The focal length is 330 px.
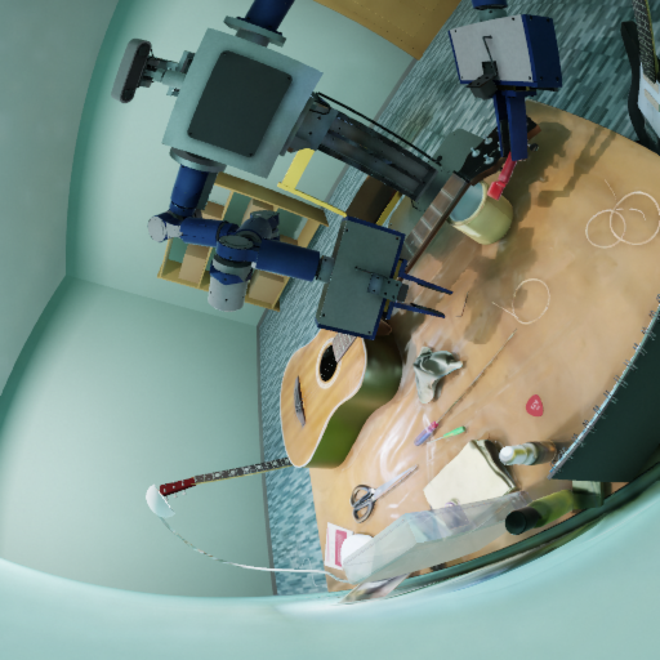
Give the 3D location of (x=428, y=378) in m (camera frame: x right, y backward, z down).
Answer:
(0.161, -0.520, 0.079)

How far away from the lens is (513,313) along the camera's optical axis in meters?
0.43

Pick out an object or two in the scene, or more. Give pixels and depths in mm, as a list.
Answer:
- acoustic guitar (344, 395): 613 mm
- green bottle (549, 504): 240 mm
- grey crumpled cloth (442, 361): 512 mm
- translucent plastic storage box (379, 561): 242 mm
- desk calendar (596, 454): 176 mm

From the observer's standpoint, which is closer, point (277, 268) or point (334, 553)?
point (277, 268)

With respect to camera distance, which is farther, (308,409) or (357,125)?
(357,125)

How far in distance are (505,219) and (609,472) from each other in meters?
0.40

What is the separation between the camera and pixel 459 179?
0.45 meters

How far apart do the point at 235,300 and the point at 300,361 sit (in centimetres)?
41.6

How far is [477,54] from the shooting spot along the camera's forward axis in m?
0.28

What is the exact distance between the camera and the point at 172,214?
2.527 feet

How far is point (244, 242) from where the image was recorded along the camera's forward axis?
16.25 inches

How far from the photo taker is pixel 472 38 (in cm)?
26.3

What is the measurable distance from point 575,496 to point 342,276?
1.309 ft

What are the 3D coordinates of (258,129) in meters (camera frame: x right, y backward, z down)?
(-0.155, -0.613, -0.434)

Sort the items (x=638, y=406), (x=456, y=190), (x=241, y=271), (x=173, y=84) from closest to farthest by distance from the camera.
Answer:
(x=638, y=406)
(x=241, y=271)
(x=456, y=190)
(x=173, y=84)

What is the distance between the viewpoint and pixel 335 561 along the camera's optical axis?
62.0 centimetres

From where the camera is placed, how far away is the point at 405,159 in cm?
98.7

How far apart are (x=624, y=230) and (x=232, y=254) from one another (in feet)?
1.66
